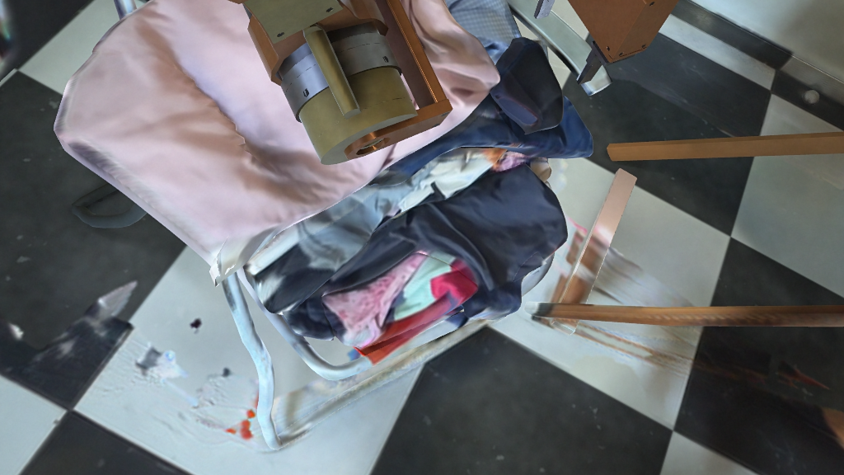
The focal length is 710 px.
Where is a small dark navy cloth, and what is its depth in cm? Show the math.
Location: (540, 110)
Edges: (495, 100), (554, 73)
Span in the image = √((554 − 495)² + (100 − 73)²) = 65 px
True span ≈ 7.8 cm
Depth = focal length × true span / span in the image = 710 × 7.8 / 65 = 85.2 cm
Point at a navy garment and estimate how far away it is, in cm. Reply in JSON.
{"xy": [488, 250], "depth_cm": 86.9}
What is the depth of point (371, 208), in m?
0.788
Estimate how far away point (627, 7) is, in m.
0.622
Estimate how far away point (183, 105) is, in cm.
68.0
